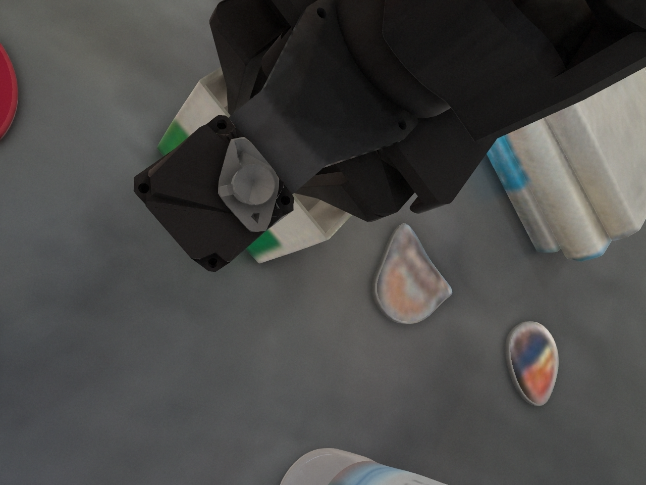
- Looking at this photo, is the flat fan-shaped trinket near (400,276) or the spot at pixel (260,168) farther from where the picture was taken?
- The flat fan-shaped trinket near (400,276)
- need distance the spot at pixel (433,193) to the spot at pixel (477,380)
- 23.6 centimetres
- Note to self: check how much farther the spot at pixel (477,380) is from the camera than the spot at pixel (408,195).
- 16.8 centimetres
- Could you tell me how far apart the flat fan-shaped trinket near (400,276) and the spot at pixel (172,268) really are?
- 15.1 centimetres
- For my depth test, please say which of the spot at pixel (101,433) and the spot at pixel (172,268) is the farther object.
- The spot at pixel (172,268)
